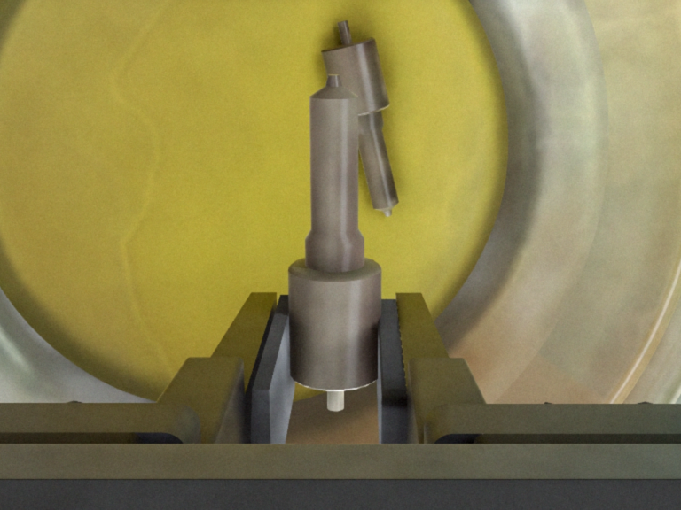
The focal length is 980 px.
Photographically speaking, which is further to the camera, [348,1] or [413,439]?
[348,1]

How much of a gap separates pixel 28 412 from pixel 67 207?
0.166m

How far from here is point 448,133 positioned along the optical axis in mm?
252

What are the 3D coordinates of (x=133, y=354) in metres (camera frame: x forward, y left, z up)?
(0.251, 0.053, -0.026)

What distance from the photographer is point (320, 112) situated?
13.5cm

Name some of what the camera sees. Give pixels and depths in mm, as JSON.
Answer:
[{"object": "loose nozzle", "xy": [340, 347], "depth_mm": 140}]

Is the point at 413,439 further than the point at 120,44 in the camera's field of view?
No

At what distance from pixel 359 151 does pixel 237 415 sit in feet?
0.485

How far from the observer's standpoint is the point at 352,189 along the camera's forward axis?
13.9 centimetres

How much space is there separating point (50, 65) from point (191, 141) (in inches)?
1.46

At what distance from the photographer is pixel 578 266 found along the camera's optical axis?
0.250 meters

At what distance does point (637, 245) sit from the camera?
0.806 feet

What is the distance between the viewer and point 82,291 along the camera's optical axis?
0.245m

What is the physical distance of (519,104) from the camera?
25.1 cm

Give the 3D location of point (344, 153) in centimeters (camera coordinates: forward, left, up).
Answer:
(13.6, -0.1, 1.4)

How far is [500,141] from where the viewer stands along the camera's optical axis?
0.255 meters

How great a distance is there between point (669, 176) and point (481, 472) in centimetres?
19.6
